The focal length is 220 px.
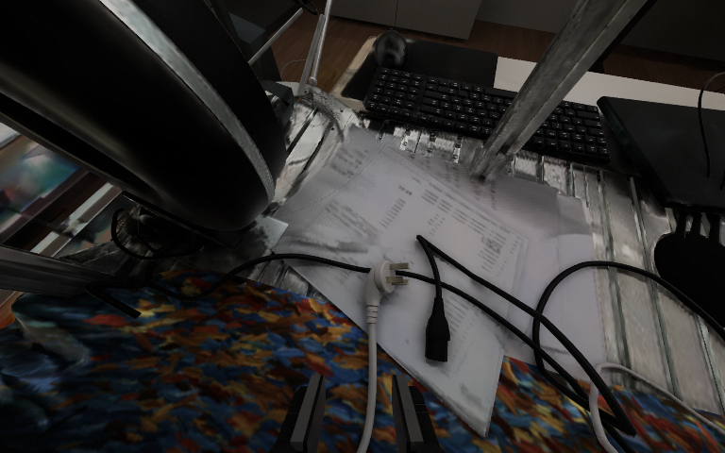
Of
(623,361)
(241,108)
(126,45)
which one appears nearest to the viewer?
(126,45)

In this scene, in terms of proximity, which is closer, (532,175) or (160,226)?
(160,226)

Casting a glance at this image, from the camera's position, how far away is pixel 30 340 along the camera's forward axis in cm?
21.8

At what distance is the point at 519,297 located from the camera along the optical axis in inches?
9.52

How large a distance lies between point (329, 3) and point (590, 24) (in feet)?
1.137

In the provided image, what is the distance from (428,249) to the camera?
24.7 cm

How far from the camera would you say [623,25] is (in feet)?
0.498

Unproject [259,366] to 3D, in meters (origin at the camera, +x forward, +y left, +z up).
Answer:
(0.215, 0.100, -0.135)

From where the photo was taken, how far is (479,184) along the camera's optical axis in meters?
0.304

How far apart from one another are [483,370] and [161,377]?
0.305 m

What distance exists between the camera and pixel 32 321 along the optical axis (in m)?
0.206

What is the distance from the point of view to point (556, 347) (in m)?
0.221

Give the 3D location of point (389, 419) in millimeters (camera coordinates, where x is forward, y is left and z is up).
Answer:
(198, -24, -171)

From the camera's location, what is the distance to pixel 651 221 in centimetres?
28.7

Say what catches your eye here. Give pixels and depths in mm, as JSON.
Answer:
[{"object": "mouse", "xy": [395, 46], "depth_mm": 422}, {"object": "keyboard", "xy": [446, 104], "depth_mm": 367}, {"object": "power cord plug", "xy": [377, 277], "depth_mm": 217}, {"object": "black power cable", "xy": [619, 421], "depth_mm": 142}, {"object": "black connector", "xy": [438, 326], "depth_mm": 213}]

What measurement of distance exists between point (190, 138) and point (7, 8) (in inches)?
2.17

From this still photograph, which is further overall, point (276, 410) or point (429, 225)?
point (429, 225)

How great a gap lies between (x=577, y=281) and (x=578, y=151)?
207 mm
